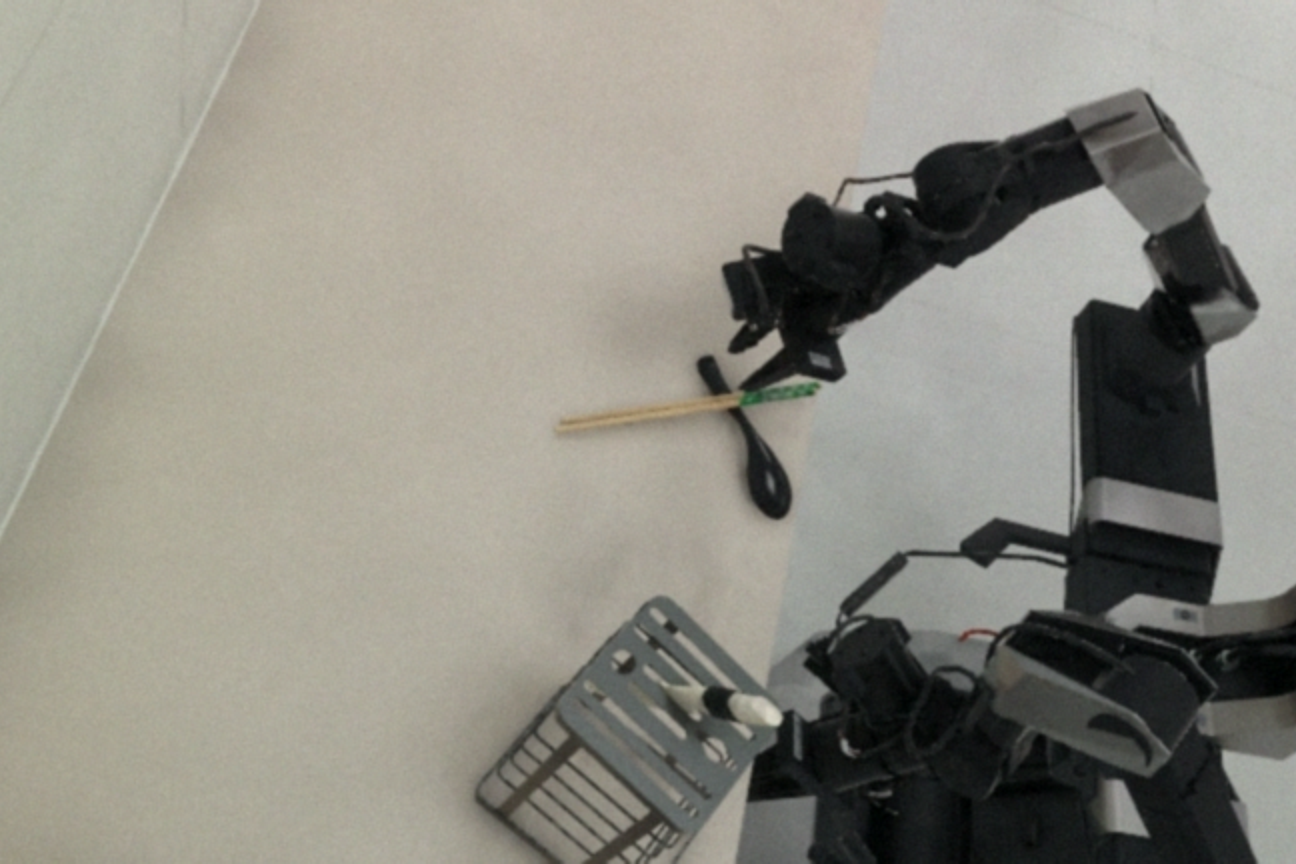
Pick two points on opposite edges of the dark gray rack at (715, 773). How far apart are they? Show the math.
Actual span ~ 12.7 cm
Edges: (560, 688), (709, 816)
Span in the image = sqrt((709 - 560)**2 + (816 - 688)**2) = 196 px
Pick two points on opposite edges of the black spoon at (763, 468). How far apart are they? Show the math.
Actual span ~ 8.5 cm
Edges: (752, 426), (778, 519)
Span in the image = sqrt((778 - 752)**2 + (519 - 426)**2) = 97 px
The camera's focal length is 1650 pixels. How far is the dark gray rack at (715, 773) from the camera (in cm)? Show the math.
Depth = focal length * actual span / span in the image = 1650 * 12.7 / 196 = 106.9 cm
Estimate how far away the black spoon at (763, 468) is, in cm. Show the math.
Depth = focal length * actual span / span in the image = 1650 * 8.5 / 97 = 144.6 cm
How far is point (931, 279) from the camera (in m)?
2.696
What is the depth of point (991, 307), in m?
2.705
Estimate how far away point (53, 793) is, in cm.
114.5
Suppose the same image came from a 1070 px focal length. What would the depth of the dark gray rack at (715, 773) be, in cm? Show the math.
Depth = focal length * actual span / span in the image = 1070 * 12.7 / 196 = 69.3 cm
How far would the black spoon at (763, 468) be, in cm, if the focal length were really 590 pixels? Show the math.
Depth = focal length * actual span / span in the image = 590 * 8.5 / 97 = 51.7 cm
